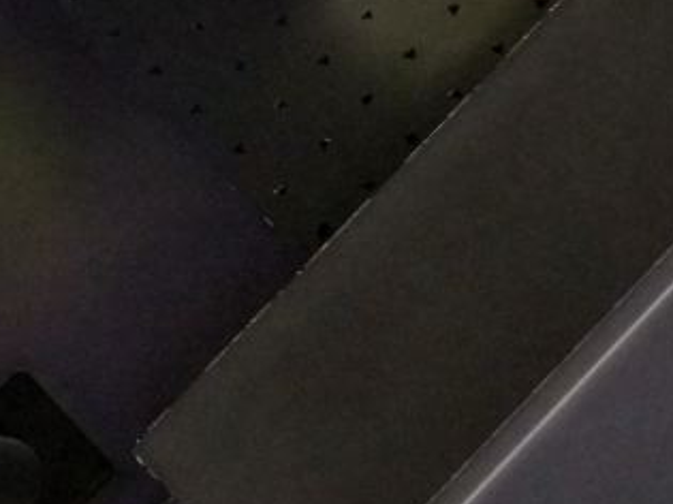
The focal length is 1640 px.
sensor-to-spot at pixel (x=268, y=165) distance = 67.0 cm
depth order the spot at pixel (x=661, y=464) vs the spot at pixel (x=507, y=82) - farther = the spot at pixel (x=507, y=82)
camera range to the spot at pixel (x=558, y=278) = 55.9 cm
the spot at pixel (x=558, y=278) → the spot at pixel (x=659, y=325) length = 23.8 cm
